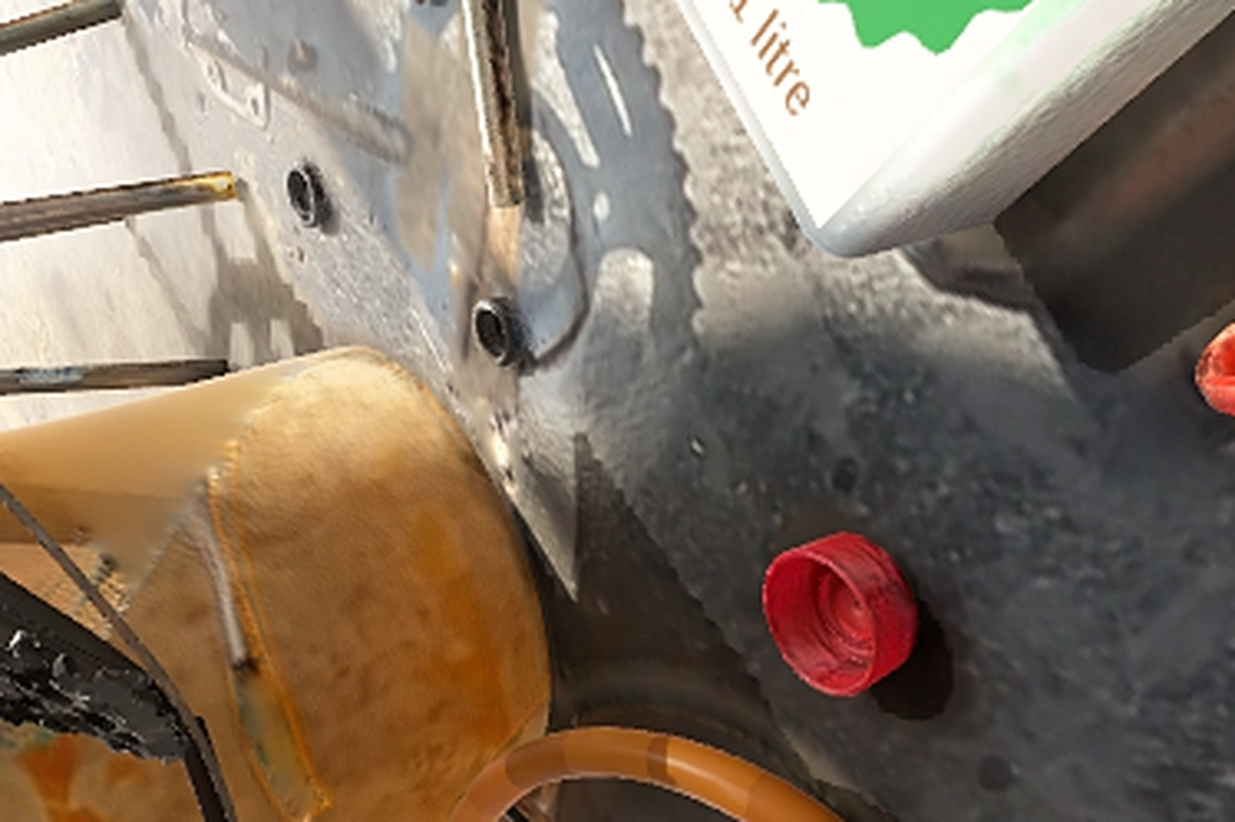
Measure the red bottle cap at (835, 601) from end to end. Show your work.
Physical span ≈ 4.0 cm
Edge pixels: (807, 544), (875, 679)
Apparent span = √((875 − 807)² + (679 − 544)²) = 151 px
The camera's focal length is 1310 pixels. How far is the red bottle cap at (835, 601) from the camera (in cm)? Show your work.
Depth = focal length × physical span / apparent span = 1310 × 4.0 / 151 = 34.7 cm
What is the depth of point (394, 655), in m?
0.464
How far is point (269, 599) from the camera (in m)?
0.439
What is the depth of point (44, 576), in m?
0.407
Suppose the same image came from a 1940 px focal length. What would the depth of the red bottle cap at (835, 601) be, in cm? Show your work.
Depth = focal length × physical span / apparent span = 1940 × 4.0 / 151 = 51.4 cm
